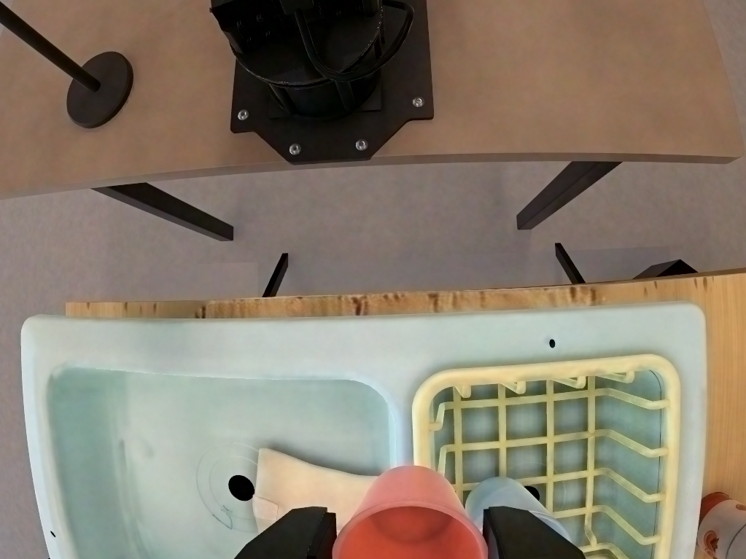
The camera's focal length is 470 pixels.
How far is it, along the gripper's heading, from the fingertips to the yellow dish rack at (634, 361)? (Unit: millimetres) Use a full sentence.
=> The gripper's remaining advance to be level with the yellow dish rack at (634, 361) is 74mm.
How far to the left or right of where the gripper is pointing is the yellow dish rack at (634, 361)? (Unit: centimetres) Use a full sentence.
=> I need to move sideways to line up with the yellow dish rack at (634, 361), and the move is 10.6cm right.
